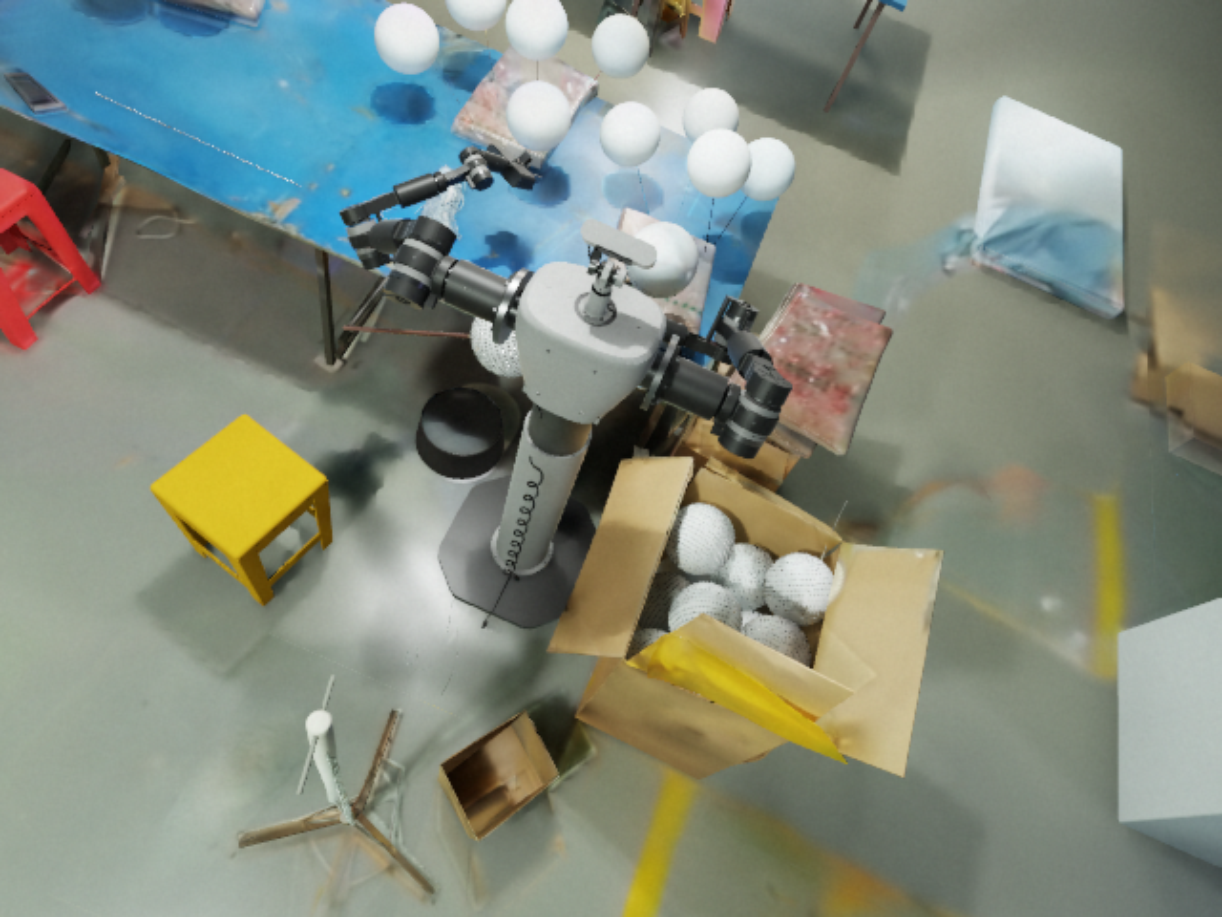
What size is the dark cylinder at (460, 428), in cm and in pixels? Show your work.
Actual span: about 33.4 cm
Edge pixels: (460, 388), (460, 479)
Span in the image = 479 - 388 = 91 px
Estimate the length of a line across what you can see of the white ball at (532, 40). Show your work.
Actual span: about 17.8 cm
Edge pixels: (507, 40), (564, 40)
Span in the image = 564 - 507 = 57 px
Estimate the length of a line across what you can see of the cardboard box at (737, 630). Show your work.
Actual span: about 90.3 cm
Edge pixels: (580, 569), (918, 701)
Span in the image = sqrt((918 - 580)^2 + (701 - 569)^2) = 363 px
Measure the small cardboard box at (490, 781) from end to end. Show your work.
Actual span: about 30.4 cm
Edge pixels: (452, 807), (545, 747)
Span in the image = sqrt((545 - 452)^2 + (807 - 747)^2) = 111 px
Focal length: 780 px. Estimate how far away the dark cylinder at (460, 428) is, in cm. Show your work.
Depth = focal length * actual span / span in the image = 780 * 33.4 / 91 = 286.3 cm
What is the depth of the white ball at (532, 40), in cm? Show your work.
Depth = focal length * actual span / span in the image = 780 * 17.8 / 57 = 243.6 cm
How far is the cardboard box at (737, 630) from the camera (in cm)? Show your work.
Depth = focal length * actual span / span in the image = 780 * 90.3 / 363 = 194.0 cm
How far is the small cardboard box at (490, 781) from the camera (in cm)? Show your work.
Depth = focal length * actual span / span in the image = 780 * 30.4 / 111 = 213.6 cm
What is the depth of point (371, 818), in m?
2.240
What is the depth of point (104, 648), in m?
2.300
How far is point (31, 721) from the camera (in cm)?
217.2
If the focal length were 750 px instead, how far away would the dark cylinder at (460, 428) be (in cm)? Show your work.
Depth = focal length * actual span / span in the image = 750 * 33.4 / 91 = 275.3 cm
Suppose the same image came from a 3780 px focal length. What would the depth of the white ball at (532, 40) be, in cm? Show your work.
Depth = focal length * actual span / span in the image = 3780 * 17.8 / 57 = 1180.4 cm
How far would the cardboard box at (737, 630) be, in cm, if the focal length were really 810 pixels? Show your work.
Depth = focal length * actual span / span in the image = 810 * 90.3 / 363 = 201.5 cm
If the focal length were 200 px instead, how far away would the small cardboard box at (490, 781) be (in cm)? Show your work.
Depth = focal length * actual span / span in the image = 200 * 30.4 / 111 = 54.8 cm
